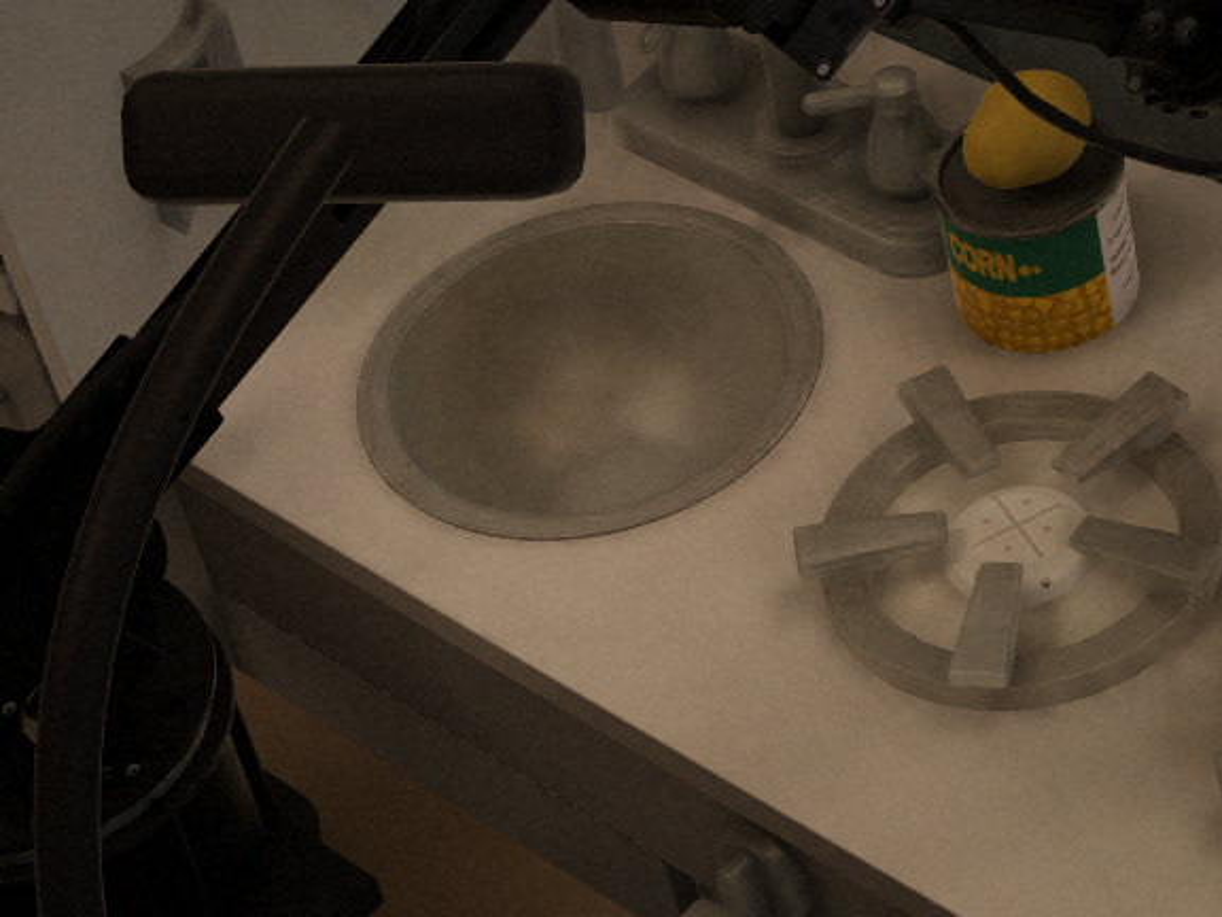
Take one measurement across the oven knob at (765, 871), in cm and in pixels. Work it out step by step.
Actual size: about 2.7 cm
Edges: (717, 871), (801, 871)
Size in the image = 801 - 717 = 84 px
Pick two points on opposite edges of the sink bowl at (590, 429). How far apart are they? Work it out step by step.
Actual size: about 16.3 cm
Edges: (358, 428), (820, 313)
Size in the image = sqrt((820 - 358)^2 + (428 - 313)^2) = 476 px
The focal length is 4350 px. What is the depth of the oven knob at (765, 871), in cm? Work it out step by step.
Depth = focal length * actual size / size in the image = 4350 * 2.7 / 84 = 139.8 cm
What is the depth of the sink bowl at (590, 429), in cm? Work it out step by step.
Depth = focal length * actual size / size in the image = 4350 * 16.3 / 476 = 149.0 cm
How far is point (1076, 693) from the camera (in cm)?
135.2
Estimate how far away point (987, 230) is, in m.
1.427
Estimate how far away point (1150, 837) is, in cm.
131.1
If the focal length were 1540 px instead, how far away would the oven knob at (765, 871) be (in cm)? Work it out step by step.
Depth = focal length * actual size / size in the image = 1540 * 2.7 / 84 = 49.5 cm
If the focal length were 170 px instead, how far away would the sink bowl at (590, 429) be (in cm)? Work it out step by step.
Depth = focal length * actual size / size in the image = 170 * 16.3 / 476 = 5.8 cm
